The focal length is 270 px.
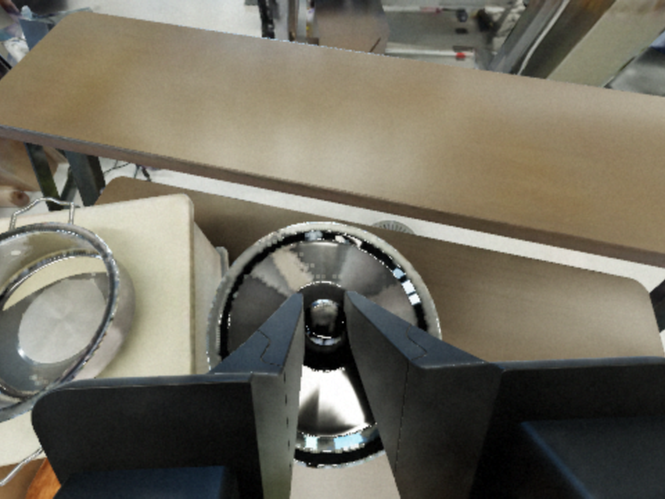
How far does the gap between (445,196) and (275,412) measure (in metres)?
0.172

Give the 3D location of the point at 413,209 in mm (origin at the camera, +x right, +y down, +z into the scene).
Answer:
(51, -26, 183)

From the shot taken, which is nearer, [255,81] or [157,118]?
[157,118]

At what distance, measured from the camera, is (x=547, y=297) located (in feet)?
1.013

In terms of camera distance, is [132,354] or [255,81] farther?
[255,81]

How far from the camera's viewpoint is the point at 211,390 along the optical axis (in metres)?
0.031

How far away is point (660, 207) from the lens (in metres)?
0.198

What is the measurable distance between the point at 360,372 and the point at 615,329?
347mm

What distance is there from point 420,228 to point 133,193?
1.043 meters

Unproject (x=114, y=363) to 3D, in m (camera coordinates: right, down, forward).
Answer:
(-0.124, 0.065, 0.136)

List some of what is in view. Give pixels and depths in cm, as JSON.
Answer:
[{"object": "silver metal pot", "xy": [67, 341], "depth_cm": 13.6}]

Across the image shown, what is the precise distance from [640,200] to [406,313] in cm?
19.3

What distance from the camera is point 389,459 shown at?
72 mm

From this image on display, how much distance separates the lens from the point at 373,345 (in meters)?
0.077

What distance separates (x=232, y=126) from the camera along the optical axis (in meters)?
0.188

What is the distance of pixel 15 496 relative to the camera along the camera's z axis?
0.140 meters

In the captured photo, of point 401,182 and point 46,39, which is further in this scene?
point 46,39

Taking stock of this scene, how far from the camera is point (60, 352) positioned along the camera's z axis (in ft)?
0.437
